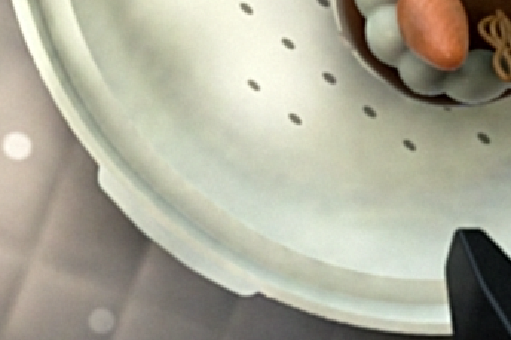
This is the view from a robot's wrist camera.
Prompt: For the fingertips, which is closer: the cream cake at (x=462, y=23) or the point at (x=288, y=140)?
Response: the cream cake at (x=462, y=23)

Prompt: Along the approach axis only, how far from the fingertips to the point at (x=474, y=175) (mm)?
Response: 115 mm

Prompt: The point at (x=474, y=175), left of the hand or right of it?
Response: right

